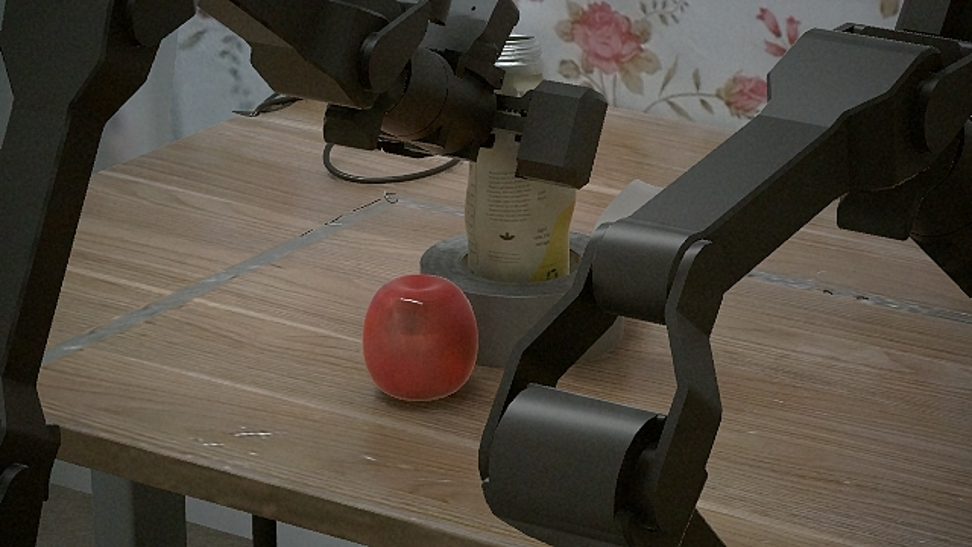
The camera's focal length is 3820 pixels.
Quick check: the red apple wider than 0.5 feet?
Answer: no
